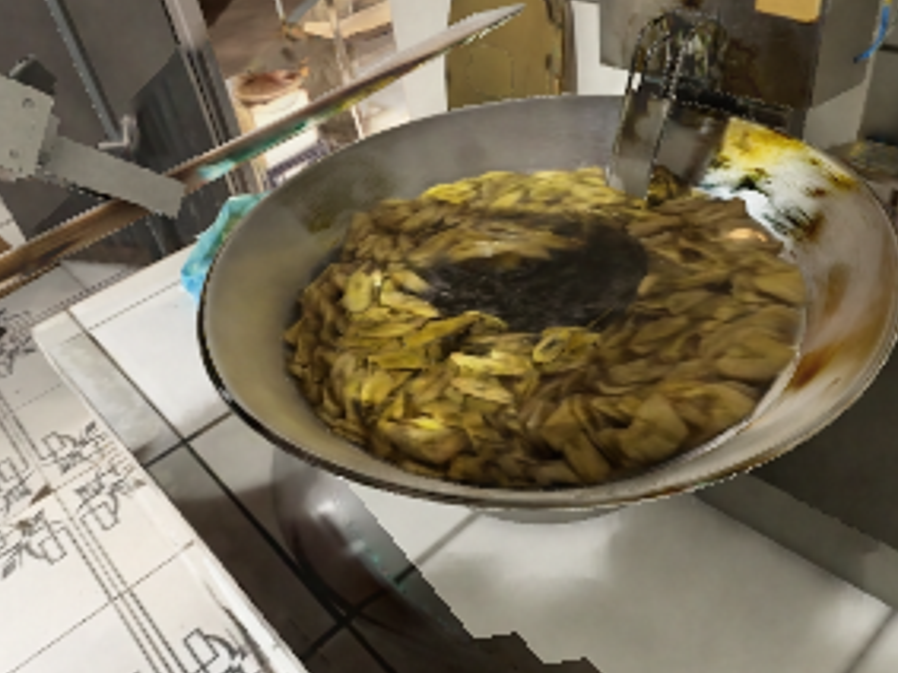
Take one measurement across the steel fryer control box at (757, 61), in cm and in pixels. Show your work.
Physical size ≈ 26.5 cm
Endpoints: (600, 61), (868, 61)
Size in the image = 868 - 600 = 268 px
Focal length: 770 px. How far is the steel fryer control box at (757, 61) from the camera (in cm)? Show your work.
Depth = focal length * physical size / size in the image = 770 * 26.5 / 268 = 76.1 cm
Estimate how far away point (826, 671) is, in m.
0.578
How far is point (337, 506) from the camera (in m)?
0.764
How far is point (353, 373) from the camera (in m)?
0.653
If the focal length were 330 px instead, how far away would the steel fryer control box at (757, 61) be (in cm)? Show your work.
Depth = focal length * physical size / size in the image = 330 * 26.5 / 268 = 32.6 cm
